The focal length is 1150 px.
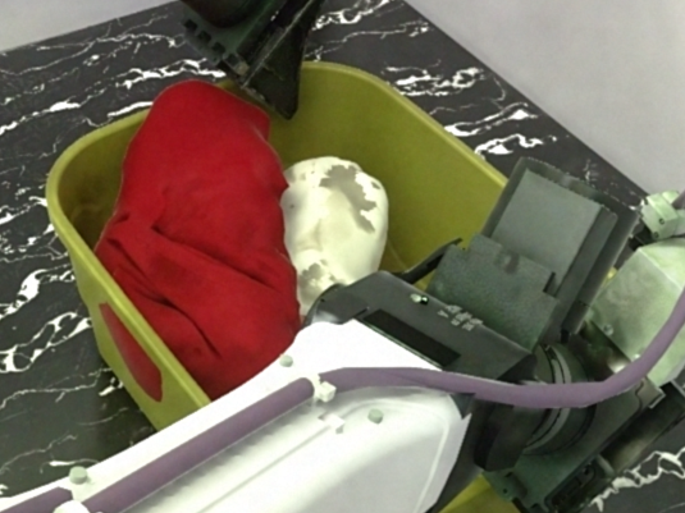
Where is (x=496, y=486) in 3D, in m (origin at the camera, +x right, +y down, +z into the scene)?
(0.077, 0.115, 0.580)

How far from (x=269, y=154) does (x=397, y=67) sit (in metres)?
0.428

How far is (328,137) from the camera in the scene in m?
0.923

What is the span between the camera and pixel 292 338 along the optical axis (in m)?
0.708

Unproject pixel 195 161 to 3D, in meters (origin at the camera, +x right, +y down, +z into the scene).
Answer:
(-0.100, -0.064, 0.782)

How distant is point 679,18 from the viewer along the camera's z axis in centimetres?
98.2

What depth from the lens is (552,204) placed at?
0.465 meters

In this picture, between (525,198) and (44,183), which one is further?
(44,183)

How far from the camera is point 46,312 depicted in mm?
914

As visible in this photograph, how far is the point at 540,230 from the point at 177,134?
0.395 metres

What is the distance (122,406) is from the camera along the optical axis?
853mm

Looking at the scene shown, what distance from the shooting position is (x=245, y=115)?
0.820m

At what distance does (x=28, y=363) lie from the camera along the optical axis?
0.876 m

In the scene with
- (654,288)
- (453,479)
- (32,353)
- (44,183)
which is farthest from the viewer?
(44,183)

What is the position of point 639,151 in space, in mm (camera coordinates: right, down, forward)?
(278, -98, 1083)

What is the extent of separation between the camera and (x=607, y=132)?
1109 mm

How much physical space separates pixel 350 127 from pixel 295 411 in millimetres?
587

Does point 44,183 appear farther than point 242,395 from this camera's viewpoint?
Yes

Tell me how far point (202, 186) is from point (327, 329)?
395mm

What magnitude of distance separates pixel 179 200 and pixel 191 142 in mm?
47

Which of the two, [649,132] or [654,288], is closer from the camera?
[654,288]

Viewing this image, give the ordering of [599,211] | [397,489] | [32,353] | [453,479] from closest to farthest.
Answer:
[397,489] < [453,479] < [599,211] < [32,353]

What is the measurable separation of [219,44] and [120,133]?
0.095 metres
